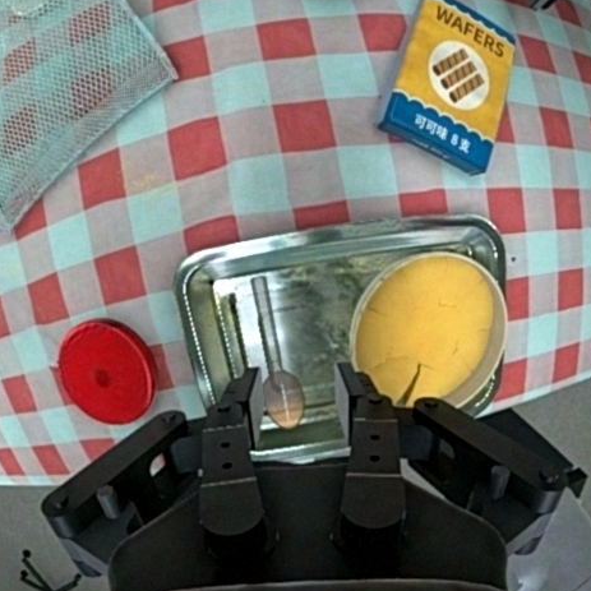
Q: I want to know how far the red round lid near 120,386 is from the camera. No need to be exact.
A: 25 cm
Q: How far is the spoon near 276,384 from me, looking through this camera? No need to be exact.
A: 27 cm
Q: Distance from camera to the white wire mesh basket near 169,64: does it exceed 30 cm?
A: no
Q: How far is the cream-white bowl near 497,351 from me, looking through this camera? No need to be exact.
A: 22 cm
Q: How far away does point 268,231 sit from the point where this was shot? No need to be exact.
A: 25 cm
